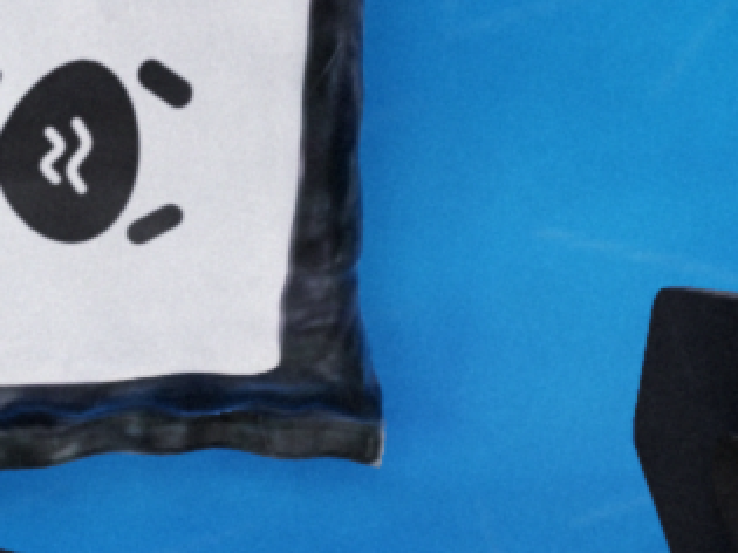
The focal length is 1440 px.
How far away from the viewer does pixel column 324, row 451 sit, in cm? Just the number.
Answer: 21.9
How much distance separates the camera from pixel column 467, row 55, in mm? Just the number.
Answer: 209
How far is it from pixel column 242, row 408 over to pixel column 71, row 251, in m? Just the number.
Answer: 0.041
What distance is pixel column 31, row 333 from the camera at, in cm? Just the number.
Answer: 18.5
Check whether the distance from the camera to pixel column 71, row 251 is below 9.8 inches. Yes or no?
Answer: yes
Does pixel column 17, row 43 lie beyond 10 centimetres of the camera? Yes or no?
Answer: yes
